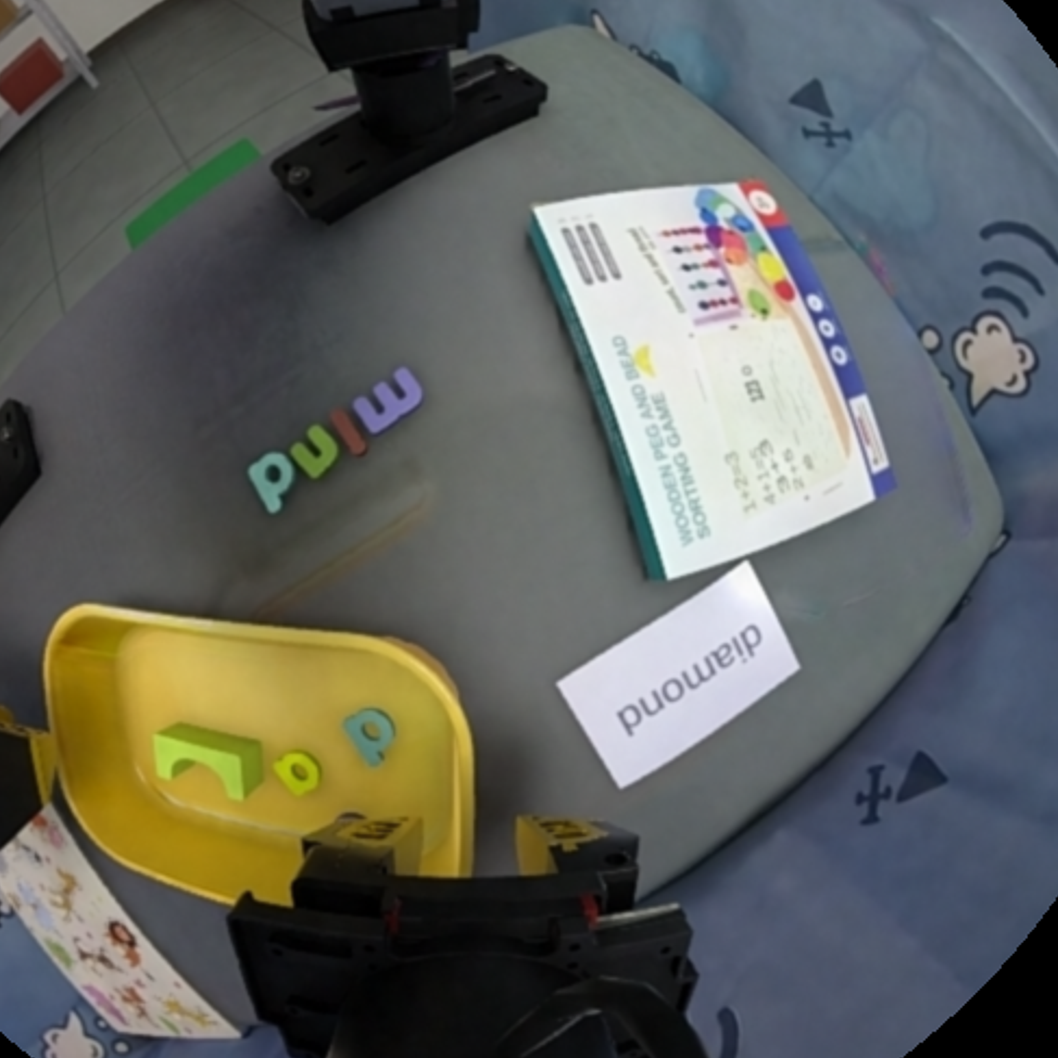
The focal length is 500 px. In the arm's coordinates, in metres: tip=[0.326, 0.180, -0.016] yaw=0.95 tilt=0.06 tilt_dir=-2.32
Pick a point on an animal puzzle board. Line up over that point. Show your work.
Animal puzzle board: at (101, 904)
Spot straight below the gripper: (471, 811)
Offset right in the picture ≈ -0.302 m
Offset up in the picture ≈ -0.196 m
Picture right, in the arm's axes = (cos(yaw), sin(yaw)) = (cos(0.95), sin(0.95)) = (0.582, 0.813)
Picture up, in the arm's axes = (-sin(yaw), cos(yaw)) = (-0.813, 0.582)
Move = offset right * picture right + offset up * picture up = -0.302 * (0.582, 0.813) + (-0.196) * (-0.813, 0.582) = (-0.016, -0.360) m
Goal = tip + move = (0.326, 0.180) + (-0.016, -0.360) = (0.310, -0.180) m
Length of the move = sqrt((-0.016)^2 + (-0.360)^2) = 0.360 m
Lined up already (within 0.02 m)? 0.360 >= 0.02, so no
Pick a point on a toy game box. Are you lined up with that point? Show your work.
Toy game box: at (639, 276)
Spot straight below the gripper: (471, 811)
Offset right in the picture ≈ 0.088 m
Offset up in the picture ≈ 0.252 m
Picture right, in the arm's axes = (cos(yaw), sin(yaw)) = (cos(0.95), sin(0.95)) = (0.582, 0.813)
Picture up, in the arm's axes = (-sin(yaw), cos(yaw)) = (-0.813, 0.582)
Move = offset right * picture right + offset up * picture up = 0.088 * (0.582, 0.813) + 0.252 * (-0.813, 0.582) = (-0.154, 0.218) m
Goal = tip + move = (0.326, 0.180) + (-0.154, 0.218) = (0.172, 0.398) m
Length of the move = sqrt((-0.154)^2 + 0.218^2) = 0.267 m
Lined up (within 0.02 m)? 0.267 >= 0.02, so no
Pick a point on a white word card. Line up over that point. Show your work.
White word card: at (728, 631)
Spot straight below the gripper: (471, 811)
Offset right in the picture ≈ 0.136 m
Offset up in the picture ≈ 0.064 m
Picture right, in the arm's axes = (cos(yaw), sin(yaw)) = (cos(0.95), sin(0.95)) = (0.582, 0.813)
Picture up, in the arm's axes = (-sin(yaw), cos(yaw)) = (-0.813, 0.582)
Move = offset right * picture right + offset up * picture up = 0.136 * (0.582, 0.813) + 0.064 * (-0.813, 0.582) = (0.027, 0.148) m
Goal = tip + move = (0.326, 0.180) + (0.027, 0.148) = (0.353, 0.328) m
Length of the move = sqrt(0.027^2 + 0.148^2) = 0.150 m
Lined up already (within 0.02 m)? 0.150 >= 0.02, so no
